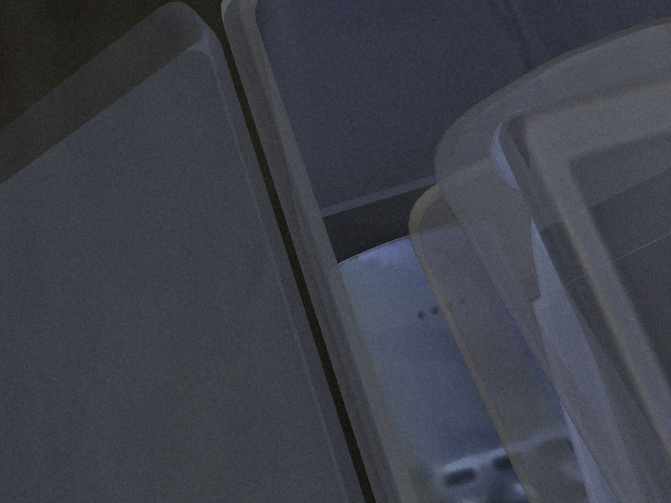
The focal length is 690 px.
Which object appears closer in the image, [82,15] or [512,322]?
[512,322]

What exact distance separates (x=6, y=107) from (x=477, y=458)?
0.599 feet

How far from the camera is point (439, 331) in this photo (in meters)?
0.178

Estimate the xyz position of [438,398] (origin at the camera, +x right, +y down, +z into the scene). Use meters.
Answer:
(0.026, 0.037, 0.172)

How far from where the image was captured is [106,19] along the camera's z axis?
9.34 inches

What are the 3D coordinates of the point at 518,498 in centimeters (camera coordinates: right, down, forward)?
(4.4, 5.9, 16.5)

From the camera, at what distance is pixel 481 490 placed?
0.165 metres

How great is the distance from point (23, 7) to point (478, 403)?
7.90 inches

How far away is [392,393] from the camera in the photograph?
0.173 metres

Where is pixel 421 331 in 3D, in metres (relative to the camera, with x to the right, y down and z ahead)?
(0.022, 0.021, 0.178)

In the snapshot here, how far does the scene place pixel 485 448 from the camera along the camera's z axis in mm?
168

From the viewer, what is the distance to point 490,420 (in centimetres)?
17.0

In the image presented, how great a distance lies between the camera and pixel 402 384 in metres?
0.173

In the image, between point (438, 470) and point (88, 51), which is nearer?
point (438, 470)

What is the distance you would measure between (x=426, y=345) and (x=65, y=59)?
6.10 inches

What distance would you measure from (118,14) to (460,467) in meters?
0.185

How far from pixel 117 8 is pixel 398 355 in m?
0.157

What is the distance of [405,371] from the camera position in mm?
175

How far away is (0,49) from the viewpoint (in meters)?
0.234

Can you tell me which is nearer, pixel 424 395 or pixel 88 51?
pixel 424 395
